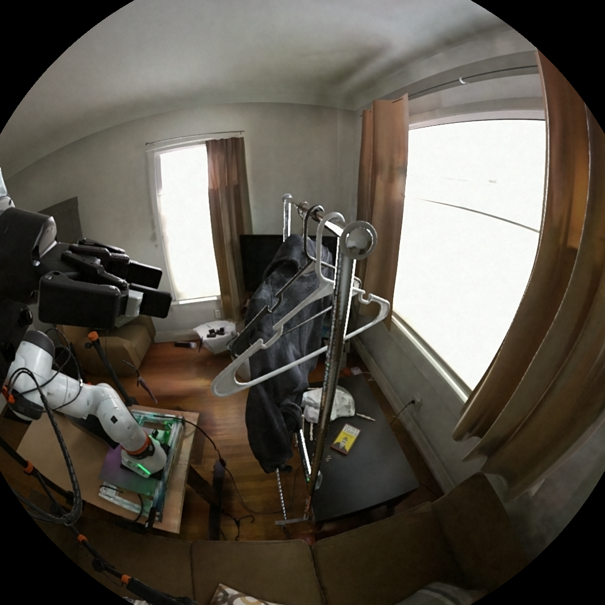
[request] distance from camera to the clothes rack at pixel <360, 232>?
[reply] The depth is 22.4 cm.
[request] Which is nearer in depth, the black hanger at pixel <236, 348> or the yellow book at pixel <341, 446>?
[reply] The nearer one is the black hanger.
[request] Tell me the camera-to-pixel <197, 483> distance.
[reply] I'd estimate 82.0 cm.
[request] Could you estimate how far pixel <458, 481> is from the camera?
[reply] 100.3 cm.
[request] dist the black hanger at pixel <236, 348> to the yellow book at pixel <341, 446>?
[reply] That's roughly 107.1 cm.
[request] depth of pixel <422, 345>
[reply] Pixel <422, 345> sits about 140.9 cm away.
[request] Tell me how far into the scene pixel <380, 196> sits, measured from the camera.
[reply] Around 144.6 cm.
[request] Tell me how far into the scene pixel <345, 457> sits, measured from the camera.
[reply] I'd estimate 107.9 cm.
